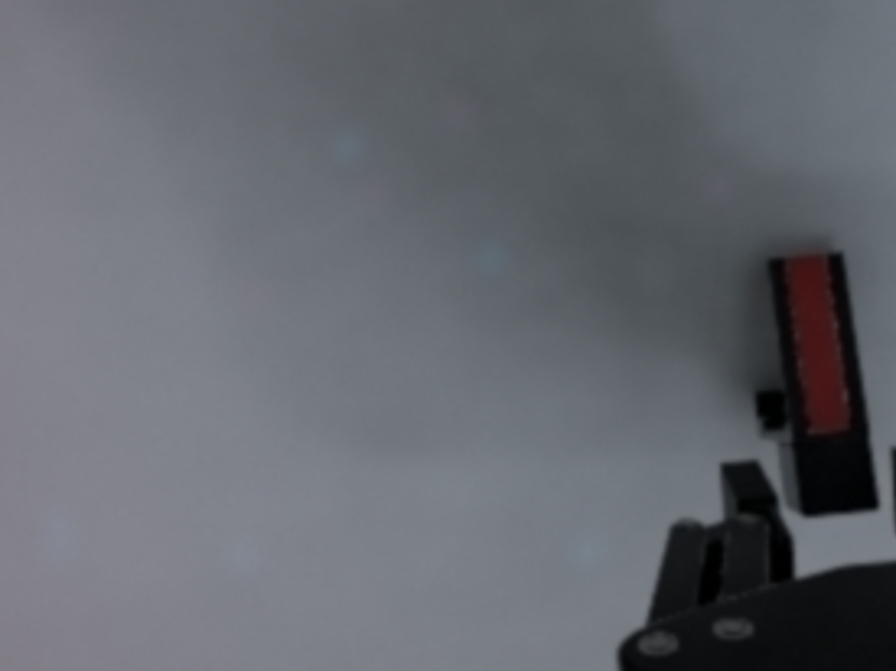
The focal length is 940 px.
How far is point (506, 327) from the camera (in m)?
0.211
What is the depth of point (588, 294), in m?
0.206
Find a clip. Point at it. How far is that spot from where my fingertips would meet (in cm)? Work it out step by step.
Where the fingertips would meet: pixel (827, 498), depth ≈ 19.1 cm
Clip: pixel (822, 451), depth ≈ 18.9 cm
Forward = object depth − fingertip depth = 18.9 − 19.1 = -0.2 cm
Right of the fingertips ≈ -0.1 cm
Down from the fingertips ≈ -1.0 cm
Total distance = √(forward² + right² + down²) = √((-0.2)² + (-0.1)² + (-1.0)²) = 1.0 cm
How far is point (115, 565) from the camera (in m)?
0.267
